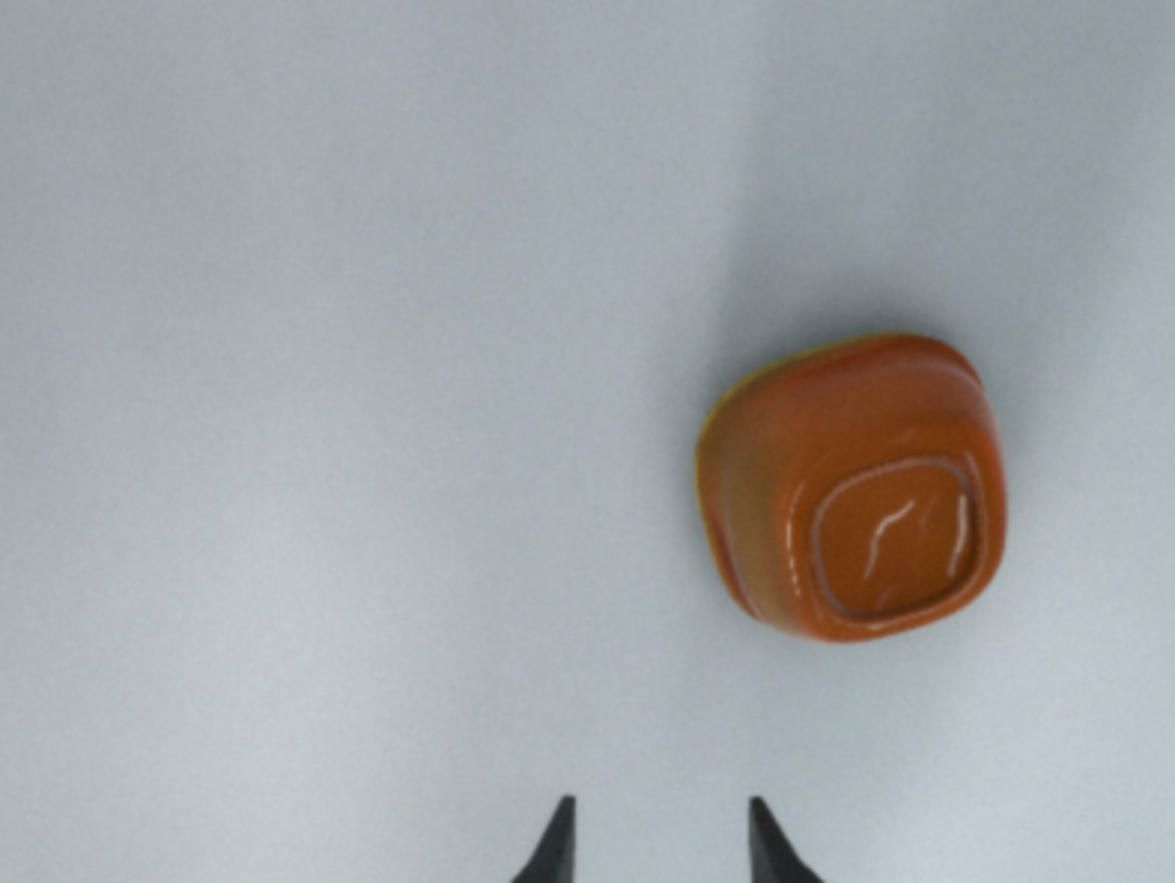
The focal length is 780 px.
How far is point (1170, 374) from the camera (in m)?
0.258
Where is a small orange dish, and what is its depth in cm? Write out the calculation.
Pixel: (815, 547)
Endpoints: (707, 535), (1004, 450)
Apparent span = sqrt((1004 - 707)**2 + (535 - 450)**2) = 309 px
True span ~ 8.9 cm
Distance = focal length * true span / apparent span = 780 * 8.9 / 309 = 22.5 cm
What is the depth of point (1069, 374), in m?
0.255
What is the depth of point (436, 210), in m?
0.216
